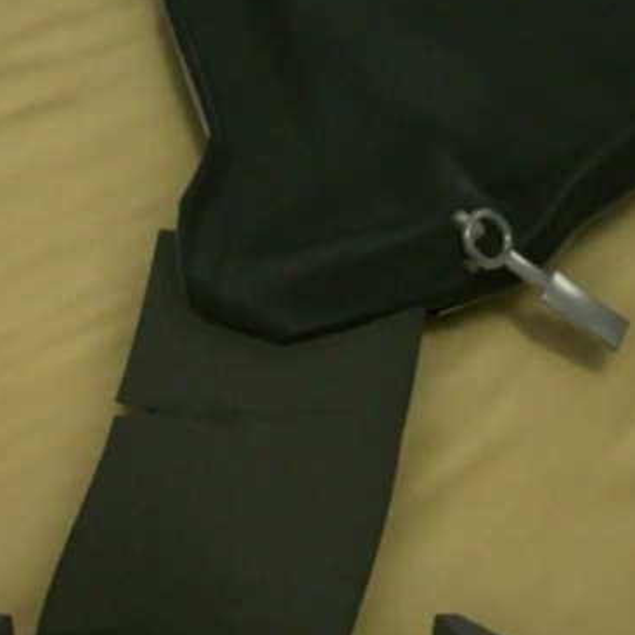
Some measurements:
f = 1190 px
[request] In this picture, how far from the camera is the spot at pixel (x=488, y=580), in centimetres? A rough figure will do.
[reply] It's 16 cm away.
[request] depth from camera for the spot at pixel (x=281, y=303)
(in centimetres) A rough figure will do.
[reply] Its depth is about 16 cm.
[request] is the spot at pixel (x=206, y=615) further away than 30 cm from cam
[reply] No
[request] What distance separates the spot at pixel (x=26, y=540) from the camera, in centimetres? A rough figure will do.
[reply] 15 cm from the camera.
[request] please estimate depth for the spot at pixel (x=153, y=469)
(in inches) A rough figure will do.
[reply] 6 in or so.
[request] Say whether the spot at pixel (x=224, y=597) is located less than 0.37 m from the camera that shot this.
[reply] Yes
